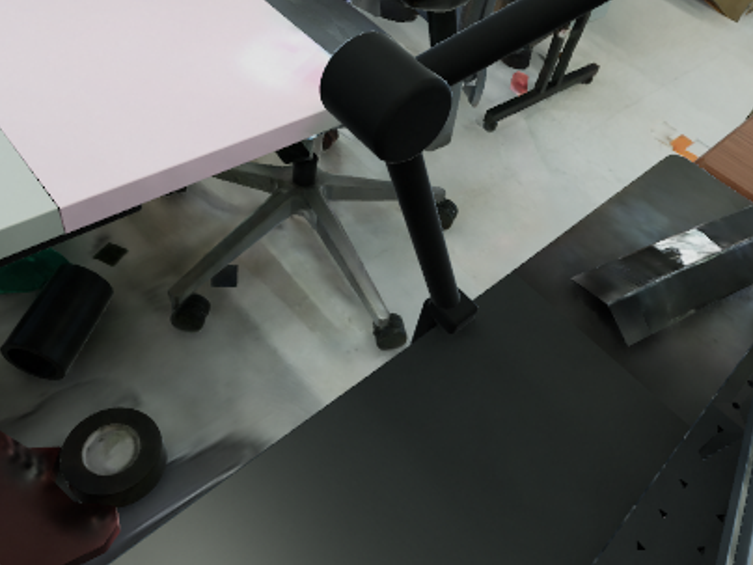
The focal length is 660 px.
the black tape roll seen at (123, 452) depth: 106.9 cm
grip width for the black hollow cylinder seen at (47, 357): 11.2 cm
the black hollow cylinder seen at (47, 357) to the black tape roll seen at (123, 452) dist: 20.9 cm
depth of the black hollow cylinder seen at (47, 357): 110.8 cm
